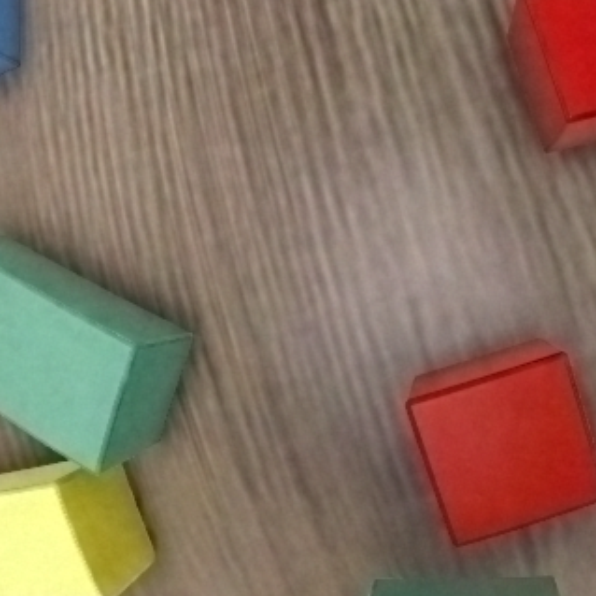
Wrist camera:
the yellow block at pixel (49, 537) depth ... 5 inches.
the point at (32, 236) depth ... 6 inches.
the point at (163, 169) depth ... 6 inches.
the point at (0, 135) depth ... 6 inches.
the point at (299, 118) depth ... 5 inches.
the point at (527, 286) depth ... 5 inches.
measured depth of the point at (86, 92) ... 6 inches.
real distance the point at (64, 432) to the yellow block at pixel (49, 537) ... 1 inch.
